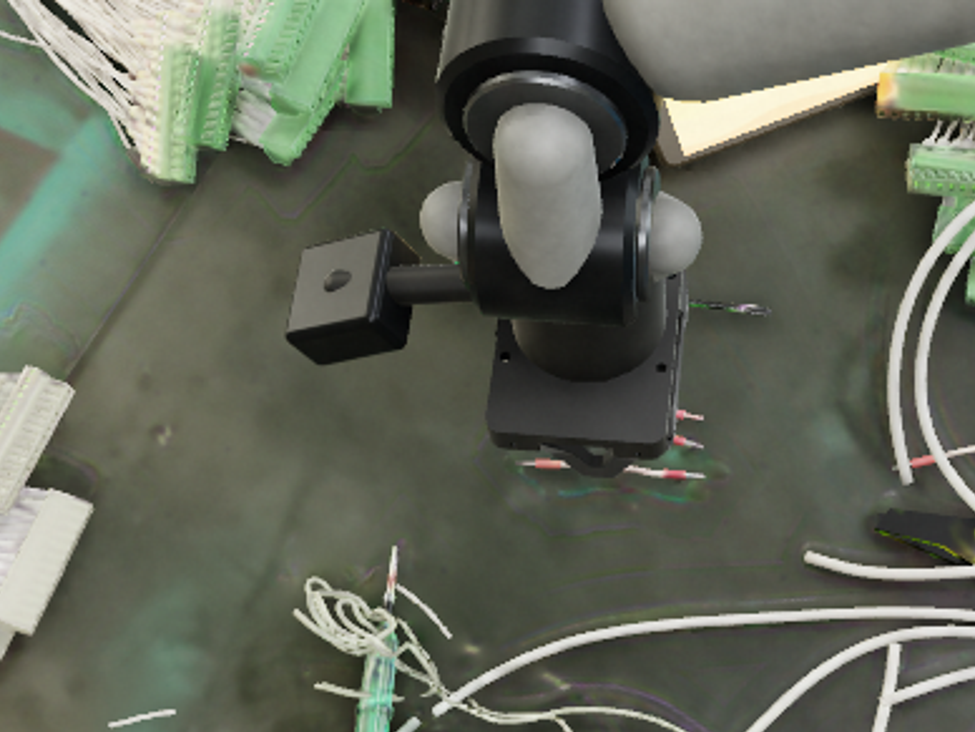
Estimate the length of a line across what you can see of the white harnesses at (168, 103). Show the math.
True size ≈ 7.9 cm
Endpoints: (168, 10), (168, 183)
Size in pixels = 183 - 10 = 173 px
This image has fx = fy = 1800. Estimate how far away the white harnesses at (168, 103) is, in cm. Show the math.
Depth = focal length × true size / size in pixels = 1800 × 7.9 / 173 = 82.2 cm
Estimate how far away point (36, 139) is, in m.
0.846
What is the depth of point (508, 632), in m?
0.751
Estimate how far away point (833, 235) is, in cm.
83.0
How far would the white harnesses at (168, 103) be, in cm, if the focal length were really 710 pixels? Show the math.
Depth = focal length × true size / size in pixels = 710 × 7.9 / 173 = 32.4 cm
